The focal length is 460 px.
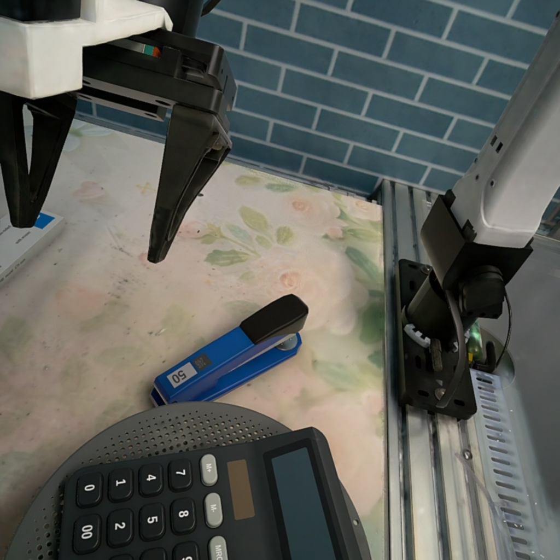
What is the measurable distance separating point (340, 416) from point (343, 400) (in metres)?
0.018

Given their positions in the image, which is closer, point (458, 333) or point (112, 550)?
point (112, 550)

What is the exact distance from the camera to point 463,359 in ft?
1.240

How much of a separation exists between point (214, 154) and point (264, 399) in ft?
0.775

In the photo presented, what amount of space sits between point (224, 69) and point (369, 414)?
0.321 metres

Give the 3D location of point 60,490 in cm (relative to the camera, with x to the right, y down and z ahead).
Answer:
(-12.3, 11.9, 25.8)

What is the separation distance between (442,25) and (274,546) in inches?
23.45

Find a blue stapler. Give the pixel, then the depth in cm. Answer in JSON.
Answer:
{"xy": [260, 336], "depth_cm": 38.2}

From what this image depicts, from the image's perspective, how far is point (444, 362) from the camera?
45.4cm

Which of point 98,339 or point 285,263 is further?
point 285,263

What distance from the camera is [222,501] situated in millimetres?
255

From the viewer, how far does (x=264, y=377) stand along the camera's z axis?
42.0 cm

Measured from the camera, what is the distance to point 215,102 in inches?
7.69

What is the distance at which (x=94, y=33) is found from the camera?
0.150m

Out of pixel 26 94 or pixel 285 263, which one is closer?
pixel 26 94

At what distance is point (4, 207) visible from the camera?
19.56 inches

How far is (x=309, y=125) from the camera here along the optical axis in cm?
68.3

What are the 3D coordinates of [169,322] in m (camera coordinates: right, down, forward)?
(-0.106, 0.041, 0.440)
